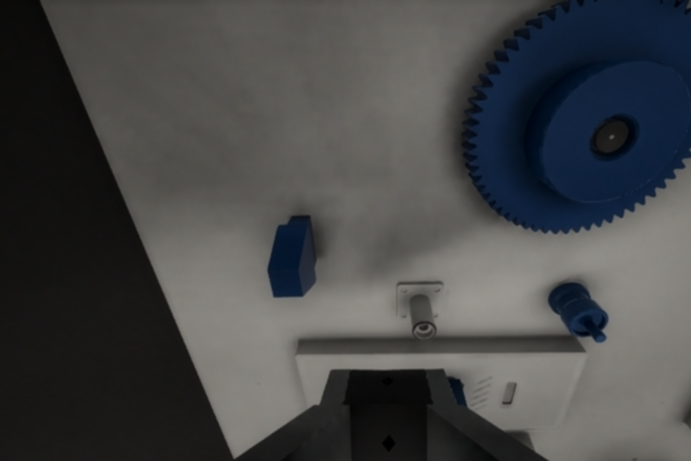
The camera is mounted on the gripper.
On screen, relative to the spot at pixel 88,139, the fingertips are lower.
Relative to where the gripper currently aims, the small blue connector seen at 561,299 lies 6.4 centimeters right and 1.5 centimeters up.
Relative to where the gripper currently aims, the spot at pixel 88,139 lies 10.0 centimeters left and 7.1 centimeters up.
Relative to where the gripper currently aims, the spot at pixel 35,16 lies 10.1 centimeters left and 10.3 centimeters up.
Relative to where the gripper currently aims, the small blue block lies 2.8 centimeters left and 3.9 centimeters up.
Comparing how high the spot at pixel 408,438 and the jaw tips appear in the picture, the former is lower.
